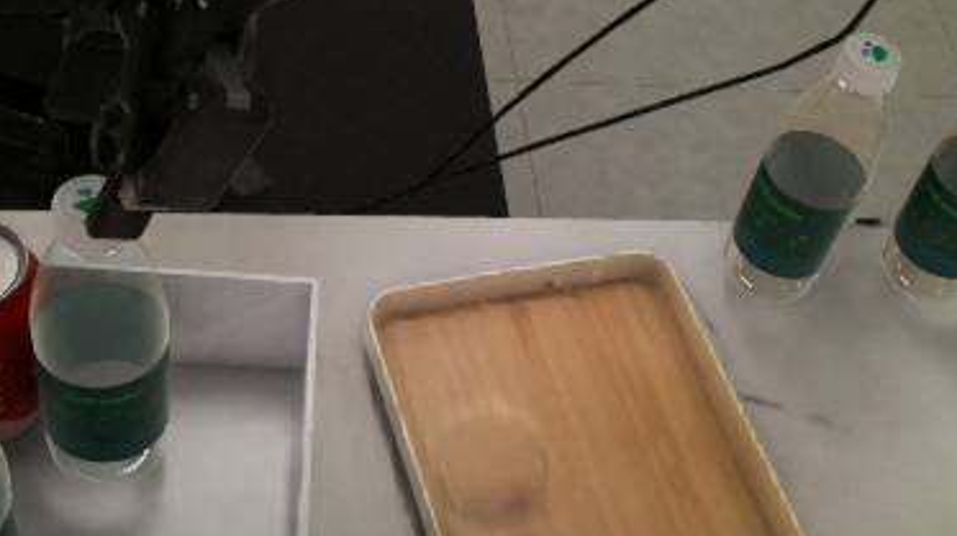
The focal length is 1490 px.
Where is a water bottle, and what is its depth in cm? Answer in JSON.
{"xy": [835, 167], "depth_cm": 81.6}
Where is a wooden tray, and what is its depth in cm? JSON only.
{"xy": [586, 521], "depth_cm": 78.7}
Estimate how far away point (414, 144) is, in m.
1.47
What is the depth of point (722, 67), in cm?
185.8
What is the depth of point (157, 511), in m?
0.74
